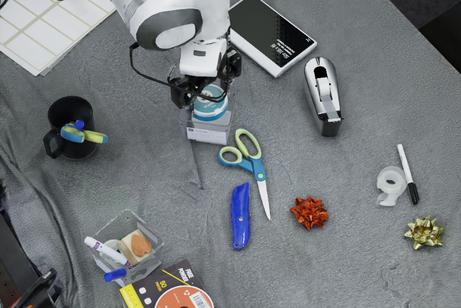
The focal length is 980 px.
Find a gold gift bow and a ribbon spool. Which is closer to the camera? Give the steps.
Gold gift bow: at (431, 234), depth ≈ 179.9 cm
Ribbon spool: at (171, 305), depth ≈ 162.3 cm
Comparison: 162.3 < 179.9
Answer: ribbon spool
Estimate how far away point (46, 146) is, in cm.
180.0
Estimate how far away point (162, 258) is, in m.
1.764
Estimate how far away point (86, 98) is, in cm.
194.9
